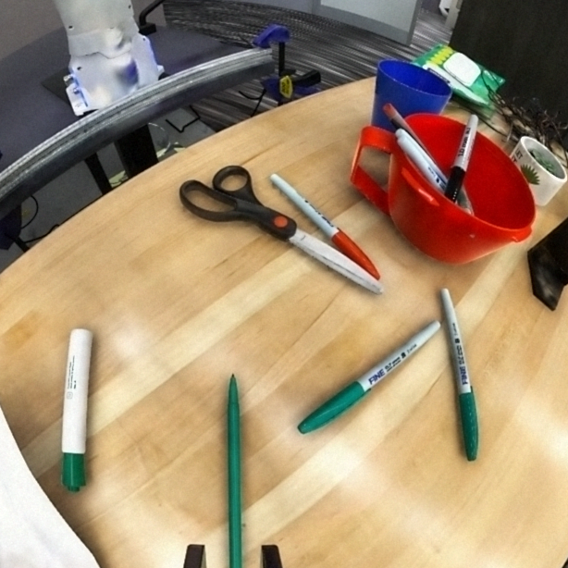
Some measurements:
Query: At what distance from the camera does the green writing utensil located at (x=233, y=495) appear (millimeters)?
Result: 172
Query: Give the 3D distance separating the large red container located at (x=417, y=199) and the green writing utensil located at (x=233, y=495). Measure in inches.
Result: 9.5
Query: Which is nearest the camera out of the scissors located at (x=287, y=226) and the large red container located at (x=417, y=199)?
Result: large red container
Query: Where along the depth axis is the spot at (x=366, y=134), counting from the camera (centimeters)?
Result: 25.0
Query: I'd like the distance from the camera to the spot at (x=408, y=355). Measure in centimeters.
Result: 23.0
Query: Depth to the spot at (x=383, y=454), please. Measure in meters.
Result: 0.201
